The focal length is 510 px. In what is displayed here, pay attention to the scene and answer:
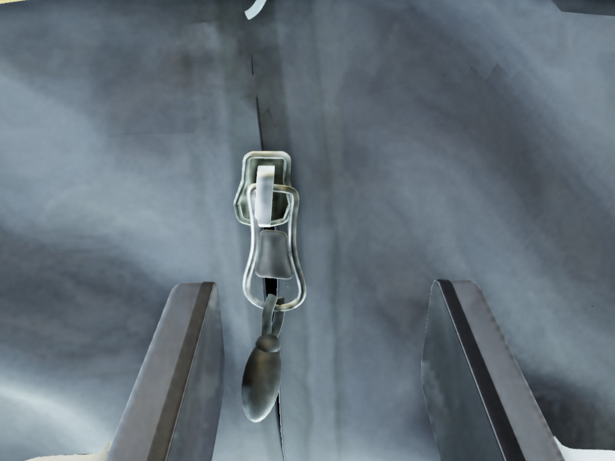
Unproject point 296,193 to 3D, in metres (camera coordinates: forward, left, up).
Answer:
(0.078, 0.002, 0.006)

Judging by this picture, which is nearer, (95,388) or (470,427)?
(470,427)

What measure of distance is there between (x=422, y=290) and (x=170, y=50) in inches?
2.64

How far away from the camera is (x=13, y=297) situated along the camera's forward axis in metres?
0.098

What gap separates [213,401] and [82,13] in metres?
0.061

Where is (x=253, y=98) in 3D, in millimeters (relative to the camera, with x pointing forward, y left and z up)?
(80, 9, 21)

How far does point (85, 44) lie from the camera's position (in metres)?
0.079

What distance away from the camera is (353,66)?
84 millimetres

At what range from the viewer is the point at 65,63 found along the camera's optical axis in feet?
0.258

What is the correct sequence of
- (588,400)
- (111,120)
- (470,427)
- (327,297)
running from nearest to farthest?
1. (470,427)
2. (111,120)
3. (327,297)
4. (588,400)

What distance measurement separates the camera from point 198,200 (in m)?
0.091

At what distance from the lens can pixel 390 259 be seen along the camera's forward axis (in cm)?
10.2

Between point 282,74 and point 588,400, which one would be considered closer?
point 282,74

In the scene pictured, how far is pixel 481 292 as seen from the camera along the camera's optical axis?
0.231 ft

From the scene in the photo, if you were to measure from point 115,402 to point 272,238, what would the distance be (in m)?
0.056

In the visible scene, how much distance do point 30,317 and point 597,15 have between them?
0.366ft

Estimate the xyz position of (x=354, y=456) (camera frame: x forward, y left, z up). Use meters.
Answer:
(0.119, -0.011, -0.053)

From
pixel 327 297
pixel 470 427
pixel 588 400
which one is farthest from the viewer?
pixel 588 400

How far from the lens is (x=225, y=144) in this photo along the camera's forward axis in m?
0.085

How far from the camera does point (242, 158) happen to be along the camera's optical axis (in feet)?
0.280

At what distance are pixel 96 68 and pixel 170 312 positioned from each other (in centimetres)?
4.1

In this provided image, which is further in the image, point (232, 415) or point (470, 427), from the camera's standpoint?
point (232, 415)
